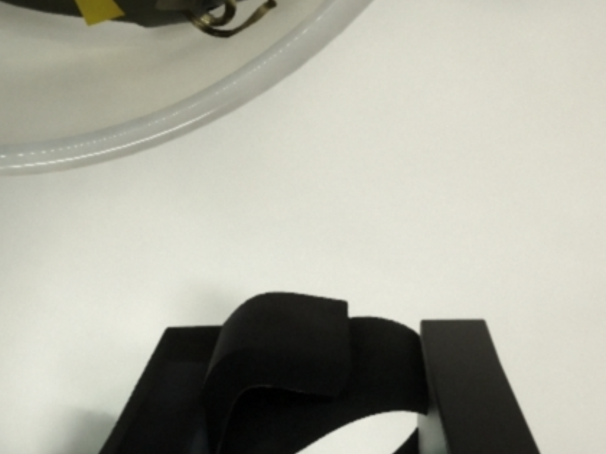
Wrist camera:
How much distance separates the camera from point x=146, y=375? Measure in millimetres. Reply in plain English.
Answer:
From the viewpoint of this photo, point x=146, y=375 is 66 millimetres away.
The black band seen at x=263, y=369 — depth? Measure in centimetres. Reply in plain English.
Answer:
Measured from the camera, the black band seen at x=263, y=369 is 5.9 centimetres away.
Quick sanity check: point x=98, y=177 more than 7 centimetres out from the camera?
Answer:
Yes
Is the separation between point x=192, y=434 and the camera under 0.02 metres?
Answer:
No
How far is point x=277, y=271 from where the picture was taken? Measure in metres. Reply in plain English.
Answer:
The range from the camera to point x=277, y=271 is 0.164 metres.
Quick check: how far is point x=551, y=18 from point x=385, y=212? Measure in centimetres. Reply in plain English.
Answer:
The segment joining point x=551, y=18 and point x=385, y=212 has a length of 5.4 centimetres.
